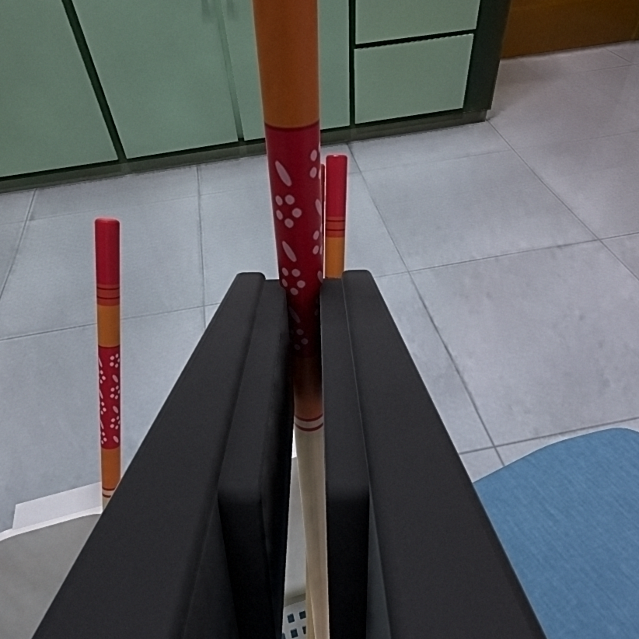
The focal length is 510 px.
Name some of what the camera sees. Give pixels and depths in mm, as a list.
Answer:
- red patterned chopstick (105, 232): 133 mm

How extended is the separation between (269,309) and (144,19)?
154.2 centimetres

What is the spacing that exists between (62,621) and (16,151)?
1.766m

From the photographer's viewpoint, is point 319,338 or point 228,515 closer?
point 228,515

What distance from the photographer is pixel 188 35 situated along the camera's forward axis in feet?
4.490

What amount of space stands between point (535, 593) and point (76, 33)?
156.7 centimetres

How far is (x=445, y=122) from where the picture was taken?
1701mm

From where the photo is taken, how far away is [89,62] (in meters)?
1.377

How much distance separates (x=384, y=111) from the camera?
1622 mm

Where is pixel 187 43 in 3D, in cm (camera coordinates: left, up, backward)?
(35.3, 73.6, -138.2)

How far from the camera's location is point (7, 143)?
1461 millimetres

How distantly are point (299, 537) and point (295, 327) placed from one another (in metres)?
0.171

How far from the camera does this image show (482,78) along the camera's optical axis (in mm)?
1627

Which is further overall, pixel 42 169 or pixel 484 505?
pixel 42 169

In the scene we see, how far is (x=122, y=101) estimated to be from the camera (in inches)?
56.91

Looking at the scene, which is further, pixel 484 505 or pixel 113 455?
pixel 484 505

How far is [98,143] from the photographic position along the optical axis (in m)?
1.512

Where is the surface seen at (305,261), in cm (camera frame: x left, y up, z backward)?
(0.2, 0.7, -6.3)
